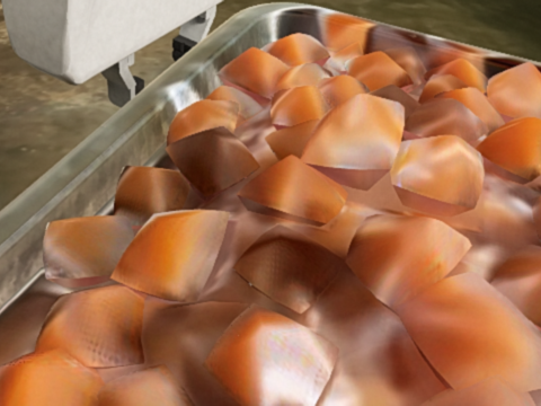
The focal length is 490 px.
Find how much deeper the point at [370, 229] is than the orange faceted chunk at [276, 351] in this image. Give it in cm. 2.4
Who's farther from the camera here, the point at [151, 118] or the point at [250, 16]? point at [250, 16]
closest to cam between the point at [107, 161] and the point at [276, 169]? point at [276, 169]
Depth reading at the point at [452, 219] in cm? 13.0
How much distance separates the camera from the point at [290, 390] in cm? 8.8
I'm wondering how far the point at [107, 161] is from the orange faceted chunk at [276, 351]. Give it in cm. 9.6
